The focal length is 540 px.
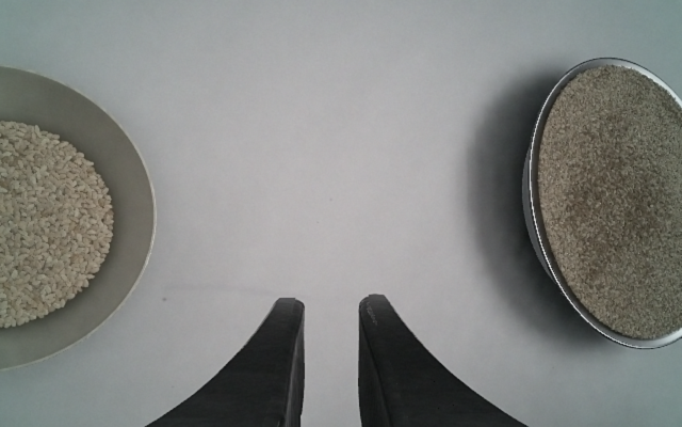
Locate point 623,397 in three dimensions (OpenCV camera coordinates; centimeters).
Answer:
(23.4, 15.2, 44.3)

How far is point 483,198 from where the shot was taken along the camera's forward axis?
0.41 metres

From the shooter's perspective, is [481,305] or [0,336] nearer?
[0,336]

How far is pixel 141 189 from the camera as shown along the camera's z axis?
0.25 meters

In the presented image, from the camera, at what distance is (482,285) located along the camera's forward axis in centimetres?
39.4

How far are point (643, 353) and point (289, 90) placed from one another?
373mm

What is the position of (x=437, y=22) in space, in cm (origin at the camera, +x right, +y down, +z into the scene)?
(7.3, -14.5, 40.8)

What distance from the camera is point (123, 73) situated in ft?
0.99

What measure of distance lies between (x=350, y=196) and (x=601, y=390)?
267 mm

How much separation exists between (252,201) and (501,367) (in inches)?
8.63

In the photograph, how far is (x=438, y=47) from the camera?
1.329 feet

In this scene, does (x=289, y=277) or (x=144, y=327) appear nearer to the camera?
(x=144, y=327)

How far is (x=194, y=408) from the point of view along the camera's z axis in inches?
3.04

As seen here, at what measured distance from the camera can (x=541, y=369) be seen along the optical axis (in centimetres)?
40.8

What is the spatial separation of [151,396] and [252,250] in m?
0.10

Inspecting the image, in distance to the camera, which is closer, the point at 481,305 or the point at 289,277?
the point at 289,277

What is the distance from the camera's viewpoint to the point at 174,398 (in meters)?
0.29
